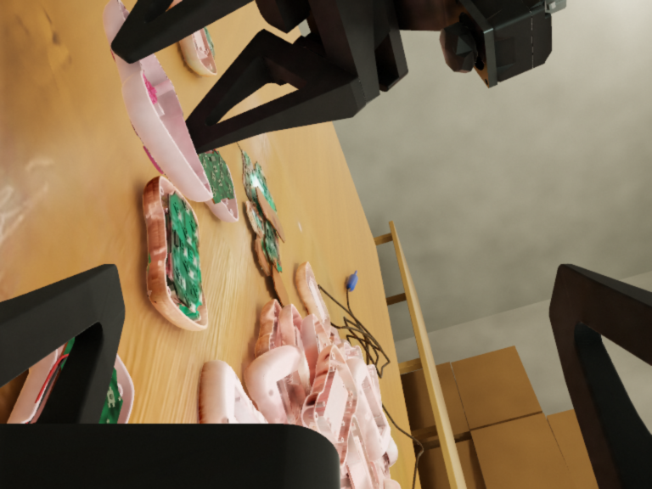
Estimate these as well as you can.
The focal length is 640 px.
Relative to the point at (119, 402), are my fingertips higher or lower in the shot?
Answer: Higher.
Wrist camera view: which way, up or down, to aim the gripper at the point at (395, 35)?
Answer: up
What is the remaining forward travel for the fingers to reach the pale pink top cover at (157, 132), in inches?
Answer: 3.3
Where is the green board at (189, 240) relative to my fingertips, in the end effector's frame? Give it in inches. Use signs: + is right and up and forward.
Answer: -3.4, -4.5, 8.6
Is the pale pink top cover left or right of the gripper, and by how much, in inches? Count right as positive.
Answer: -2.3
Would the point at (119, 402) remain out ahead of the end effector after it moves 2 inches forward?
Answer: Yes.
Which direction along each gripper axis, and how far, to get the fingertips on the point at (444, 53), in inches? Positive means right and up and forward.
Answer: 1.5, 1.0, 4.2
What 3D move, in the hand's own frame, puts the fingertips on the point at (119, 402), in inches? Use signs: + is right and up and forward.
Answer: -3.4, -4.1, 2.8
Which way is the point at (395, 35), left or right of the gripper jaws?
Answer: right
